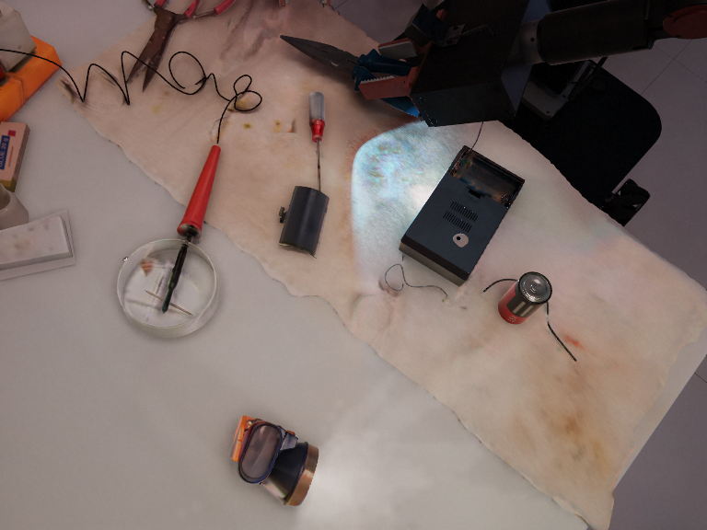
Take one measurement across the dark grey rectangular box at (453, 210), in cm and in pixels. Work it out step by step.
Actual span ~ 7.3 cm
Opposite edges: (429, 196), (494, 234)
Span in pixels = sqrt((494 - 429)**2 + (234 - 196)**2) = 75 px
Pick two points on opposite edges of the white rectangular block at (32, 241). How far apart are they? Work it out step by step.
Actual span ~ 4.7 cm
Opposite edges: (28, 222), (39, 272)
Span in pixels = sqrt((39 - 28)**2 + (272 - 222)**2) = 51 px
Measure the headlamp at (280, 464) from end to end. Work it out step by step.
Actual span ~ 6.9 cm
Opposite edges: (232, 442), (312, 479)
Span in pixels = sqrt((312 - 232)**2 + (479 - 442)**2) = 88 px
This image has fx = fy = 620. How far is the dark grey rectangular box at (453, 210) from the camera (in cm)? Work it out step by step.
Distance = focal length * actual span / span in pixels = 620 * 7.3 / 75 = 60.3 cm
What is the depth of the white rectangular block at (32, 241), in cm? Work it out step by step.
Distance = focal length * actual span / span in pixels = 620 * 4.7 / 51 = 57.1 cm
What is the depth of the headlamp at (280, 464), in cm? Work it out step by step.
Distance = focal length * actual span / span in pixels = 620 * 6.9 / 88 = 48.6 cm
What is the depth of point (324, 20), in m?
0.726
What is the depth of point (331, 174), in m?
0.643
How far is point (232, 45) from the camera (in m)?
0.697
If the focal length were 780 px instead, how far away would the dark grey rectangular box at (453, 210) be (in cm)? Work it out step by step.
Distance = focal length * actual span / span in pixels = 780 * 7.3 / 75 = 75.9 cm
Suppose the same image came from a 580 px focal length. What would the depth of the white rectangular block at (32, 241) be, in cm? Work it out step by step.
Distance = focal length * actual span / span in pixels = 580 * 4.7 / 51 = 53.5 cm
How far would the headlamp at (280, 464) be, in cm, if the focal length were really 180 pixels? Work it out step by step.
Distance = focal length * actual span / span in pixels = 180 * 6.9 / 88 = 14.1 cm
